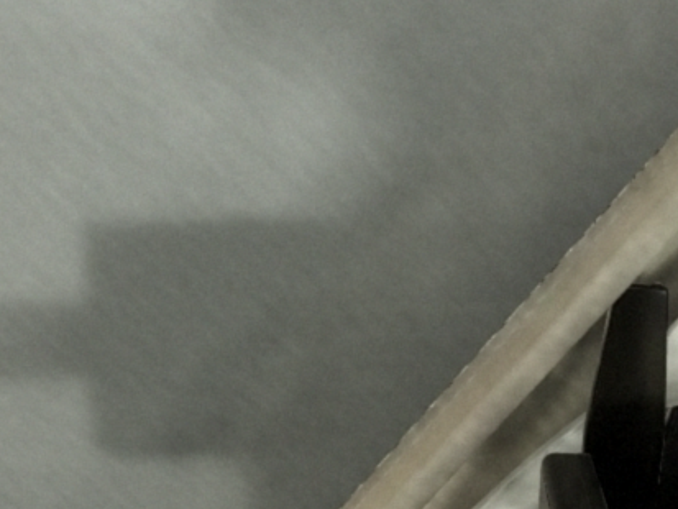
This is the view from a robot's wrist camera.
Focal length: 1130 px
The range from the camera to the point at (629,435) is seven inches.
The point at (526,422) appears at a camera distance of eight inches.
The point at (623,365) appears at a camera distance of seven inches.
The depth of the point at (558,478) is six inches.
The point at (603,391) appears at a camera distance of seven inches.
Relative to the camera, the point at (488,365) sits at a depth of six inches.
Going straight from the point at (629,435) to the point at (488,365) covers two inches.
